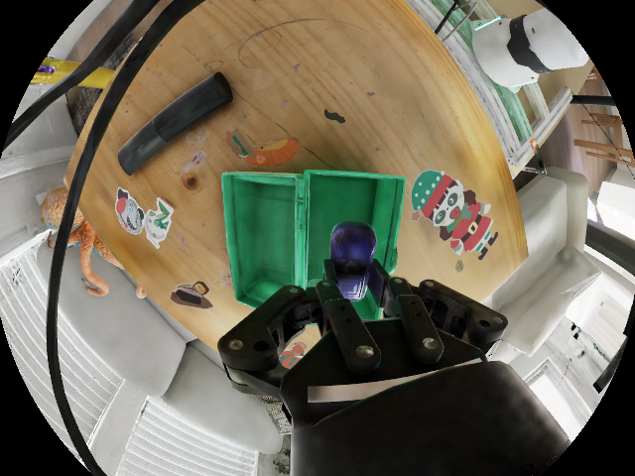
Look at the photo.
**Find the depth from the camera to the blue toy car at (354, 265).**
It's about 15.5 cm away.

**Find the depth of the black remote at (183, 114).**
It's about 16.6 cm away.

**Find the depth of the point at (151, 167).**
It's about 19.6 cm away.

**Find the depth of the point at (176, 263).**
It's about 24.1 cm away.

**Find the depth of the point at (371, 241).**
It's about 14.8 cm away.

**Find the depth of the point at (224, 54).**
It's about 15.9 cm away.

